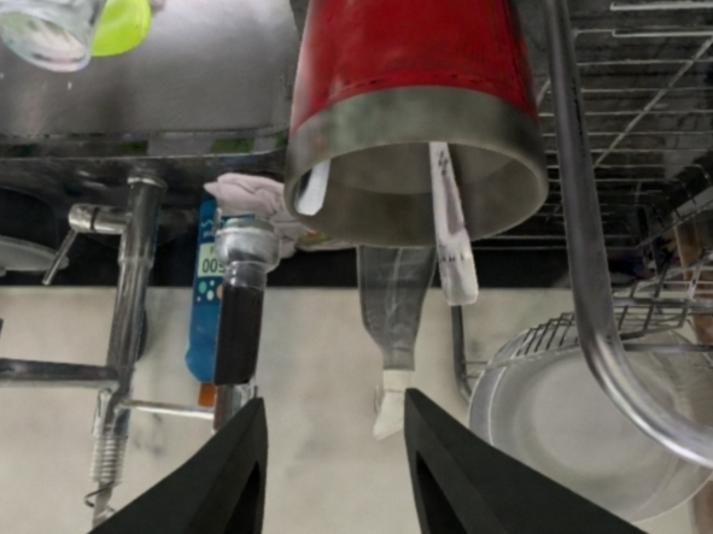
pixel (x=223, y=412) ↔ the chrome tap at pixel (x=239, y=246) distance	11.5 cm
viewer distance to the red tumbler at pixel (x=370, y=81)	13.1 cm
camera depth of the chrome tap at pixel (x=239, y=246)	32.4 cm
Euclidean pixel (x=243, y=356)–the red tumbler at pixel (x=370, y=81)	23.2 cm
camera-to-pixel (x=243, y=356) distance	31.4 cm
camera-to-pixel (x=221, y=527) distance	6.9 cm
pixel (x=75, y=82) observed depth	51.6 cm
